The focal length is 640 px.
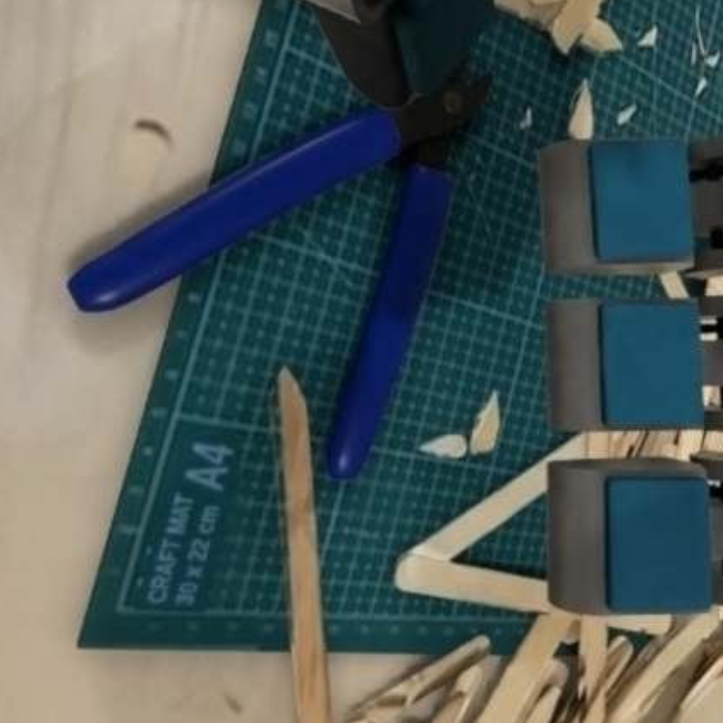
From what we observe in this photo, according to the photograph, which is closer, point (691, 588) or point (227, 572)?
point (691, 588)

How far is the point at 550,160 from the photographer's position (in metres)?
0.117

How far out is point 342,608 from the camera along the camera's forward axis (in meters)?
0.200

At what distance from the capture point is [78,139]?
0.508 ft

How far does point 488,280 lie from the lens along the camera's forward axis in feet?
0.664

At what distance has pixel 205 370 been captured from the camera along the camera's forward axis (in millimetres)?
172

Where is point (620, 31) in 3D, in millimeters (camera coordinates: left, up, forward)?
(-92, 117, 208)

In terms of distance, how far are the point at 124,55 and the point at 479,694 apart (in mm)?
225

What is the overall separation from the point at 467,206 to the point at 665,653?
193 mm

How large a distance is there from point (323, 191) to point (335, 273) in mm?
24

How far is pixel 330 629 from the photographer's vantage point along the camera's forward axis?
0.653ft

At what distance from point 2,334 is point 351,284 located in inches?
3.33

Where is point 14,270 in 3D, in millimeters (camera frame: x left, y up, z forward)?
(78, 22, 155)

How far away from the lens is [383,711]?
211 mm

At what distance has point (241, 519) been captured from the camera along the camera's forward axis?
0.183 m

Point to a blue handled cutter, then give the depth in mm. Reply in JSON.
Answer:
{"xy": [404, 291], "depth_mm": 181}

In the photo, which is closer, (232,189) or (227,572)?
(232,189)

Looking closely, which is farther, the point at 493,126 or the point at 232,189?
the point at 493,126
